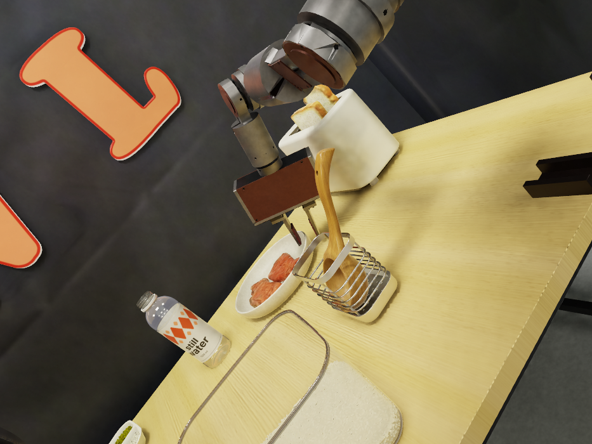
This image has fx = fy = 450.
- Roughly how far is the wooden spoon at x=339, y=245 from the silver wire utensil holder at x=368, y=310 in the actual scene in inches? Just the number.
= 3.6
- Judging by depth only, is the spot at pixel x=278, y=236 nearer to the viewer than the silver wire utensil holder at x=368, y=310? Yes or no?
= no
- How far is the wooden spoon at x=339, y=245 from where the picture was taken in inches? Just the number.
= 23.1
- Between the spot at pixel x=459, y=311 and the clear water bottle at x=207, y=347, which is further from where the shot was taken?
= clear water bottle at x=207, y=347
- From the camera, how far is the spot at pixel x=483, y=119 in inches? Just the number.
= 29.4
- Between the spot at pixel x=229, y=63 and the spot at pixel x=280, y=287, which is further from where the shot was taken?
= spot at pixel x=229, y=63
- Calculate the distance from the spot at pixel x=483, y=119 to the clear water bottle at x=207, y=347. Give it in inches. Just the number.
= 25.0
